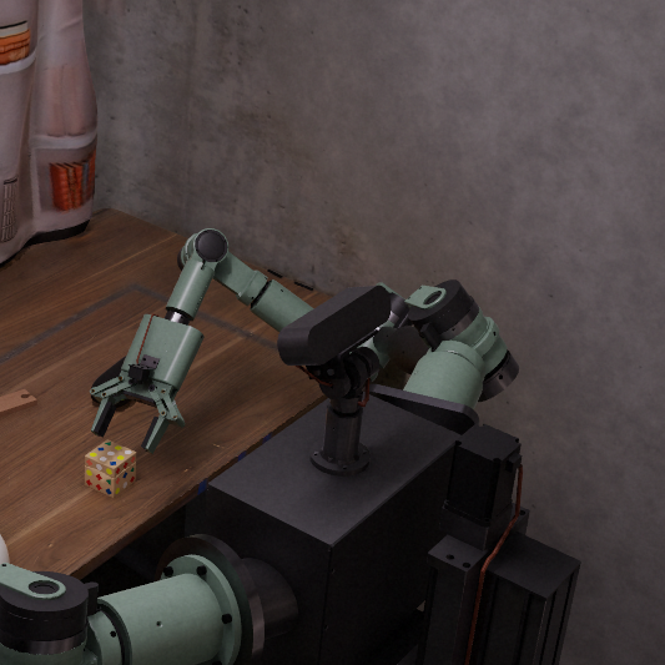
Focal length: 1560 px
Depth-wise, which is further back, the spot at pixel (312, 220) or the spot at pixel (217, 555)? The spot at pixel (312, 220).
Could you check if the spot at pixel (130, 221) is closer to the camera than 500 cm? Yes.
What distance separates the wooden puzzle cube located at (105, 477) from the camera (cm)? Approx. 236 cm.
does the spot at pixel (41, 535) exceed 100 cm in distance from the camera Yes.
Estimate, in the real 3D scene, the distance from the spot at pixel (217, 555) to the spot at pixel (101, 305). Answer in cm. Approx. 133 cm.
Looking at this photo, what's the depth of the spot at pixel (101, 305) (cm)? Approx. 288 cm.
